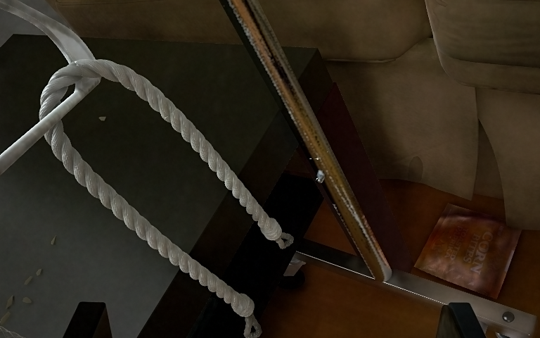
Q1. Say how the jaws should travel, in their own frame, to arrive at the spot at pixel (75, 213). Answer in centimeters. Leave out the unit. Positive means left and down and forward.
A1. [18.4, 17.5, 30.3]

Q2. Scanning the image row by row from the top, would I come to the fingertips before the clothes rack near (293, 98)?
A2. no

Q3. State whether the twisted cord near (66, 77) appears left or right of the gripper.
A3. left

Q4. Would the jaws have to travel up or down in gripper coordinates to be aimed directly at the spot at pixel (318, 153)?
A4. down

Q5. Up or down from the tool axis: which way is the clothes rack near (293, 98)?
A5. down

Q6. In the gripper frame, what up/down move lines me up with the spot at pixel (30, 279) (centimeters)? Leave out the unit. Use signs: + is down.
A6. 20.8

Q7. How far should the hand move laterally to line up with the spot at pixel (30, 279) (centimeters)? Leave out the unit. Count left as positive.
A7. 21.2

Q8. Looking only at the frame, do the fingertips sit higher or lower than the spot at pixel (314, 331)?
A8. higher

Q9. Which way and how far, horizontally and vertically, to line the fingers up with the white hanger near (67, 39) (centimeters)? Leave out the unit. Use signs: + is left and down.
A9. [13.7, -0.7]

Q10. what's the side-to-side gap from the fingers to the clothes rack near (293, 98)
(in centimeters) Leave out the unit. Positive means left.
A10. -1.8

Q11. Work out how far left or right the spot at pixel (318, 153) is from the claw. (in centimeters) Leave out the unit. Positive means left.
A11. -4.3

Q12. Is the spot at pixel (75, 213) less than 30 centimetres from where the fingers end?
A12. no

